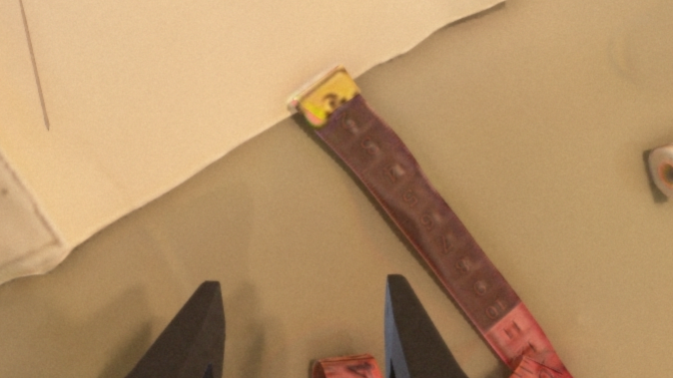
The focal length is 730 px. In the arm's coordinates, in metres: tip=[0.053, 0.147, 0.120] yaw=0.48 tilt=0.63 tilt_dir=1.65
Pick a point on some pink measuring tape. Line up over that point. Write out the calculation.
Pink measuring tape: pixel (331, 99)
Going straight down, the gripper lands at: (240, 231)
Offset right in the picture ~ 0.027 m
Offset up in the picture ~ 0.040 m
Picture right, in the arm's axes = (cos(yaw), sin(yaw)) = (cos(0.48), sin(0.48)) = (0.887, 0.462)
Picture up, in the arm's axes = (-sin(yaw), cos(yaw)) = (-0.462, 0.887)
Move = offset right * picture right + offset up * picture up = 0.027 * (0.887, 0.462) + 0.040 * (-0.462, 0.887) = (0.005, 0.048) m
Goal = tip + move = (0.053, 0.147) + (0.005, 0.048) = (0.058, 0.195) m
Distance to move = sqrt(0.005**2 + 0.048**2) = 0.048 m
Lined up before moving (within 0.02 m)? 0.048 >= 0.02, so no
